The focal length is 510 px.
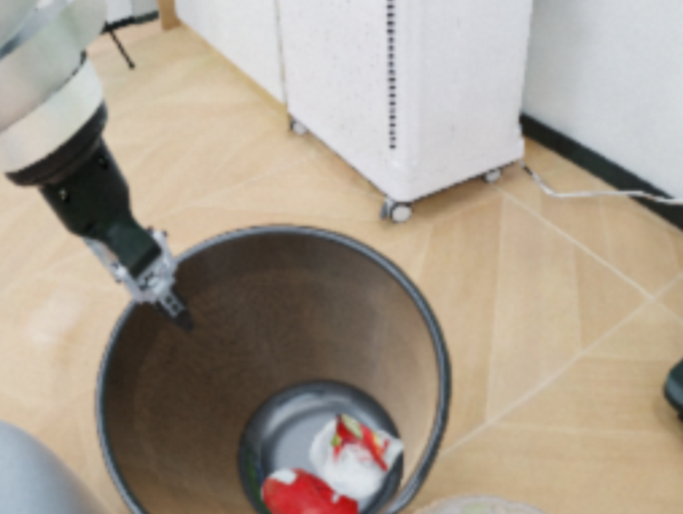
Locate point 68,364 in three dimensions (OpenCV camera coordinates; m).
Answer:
(-0.504, 0.183, 0.824)

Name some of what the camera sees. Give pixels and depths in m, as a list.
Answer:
- dark container [329,297]: 0.421 m

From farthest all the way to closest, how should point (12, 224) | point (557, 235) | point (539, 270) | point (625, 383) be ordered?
point (12, 224) > point (557, 235) > point (539, 270) > point (625, 383)

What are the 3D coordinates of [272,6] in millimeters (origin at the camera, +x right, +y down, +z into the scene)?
(-201, -620, 1176)

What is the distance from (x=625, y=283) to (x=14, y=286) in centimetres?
128.5

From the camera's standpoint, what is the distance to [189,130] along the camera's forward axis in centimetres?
147.3

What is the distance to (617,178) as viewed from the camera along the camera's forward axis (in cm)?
101.5

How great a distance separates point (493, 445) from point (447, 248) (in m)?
0.412

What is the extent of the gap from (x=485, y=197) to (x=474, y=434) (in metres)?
0.567

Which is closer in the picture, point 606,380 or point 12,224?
point 606,380

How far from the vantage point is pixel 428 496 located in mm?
581

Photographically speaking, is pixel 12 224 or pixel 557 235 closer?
pixel 557 235

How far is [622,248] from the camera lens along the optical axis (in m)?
0.876

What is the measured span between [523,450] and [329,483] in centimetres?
29.9

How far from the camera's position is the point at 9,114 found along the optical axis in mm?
200

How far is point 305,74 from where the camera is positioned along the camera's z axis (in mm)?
1134

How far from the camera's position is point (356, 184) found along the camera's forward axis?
113.5 cm

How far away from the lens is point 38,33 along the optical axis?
0.193m
